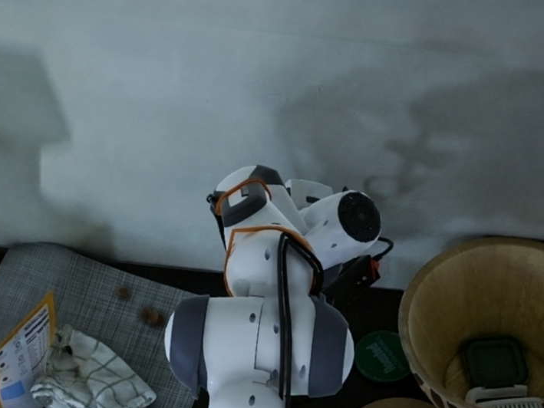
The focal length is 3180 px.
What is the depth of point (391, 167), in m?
4.321
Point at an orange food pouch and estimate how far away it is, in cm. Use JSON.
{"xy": [18, 361], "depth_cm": 427.9}
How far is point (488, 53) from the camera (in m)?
4.114
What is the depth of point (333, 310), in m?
3.703
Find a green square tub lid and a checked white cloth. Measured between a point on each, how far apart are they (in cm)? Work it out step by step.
Green square tub lid: at (506, 357), depth: about 445.5 cm
Checked white cloth: at (88, 403), depth: about 431.7 cm
Offset across the image: about 58.6 cm
Depth offset = 445.5 - 431.7 = 13.8 cm
Total distance = sqrt(offset across the image^2 + depth offset^2) = sqrt(58.6^2 + 13.8^2) = 60.2 cm
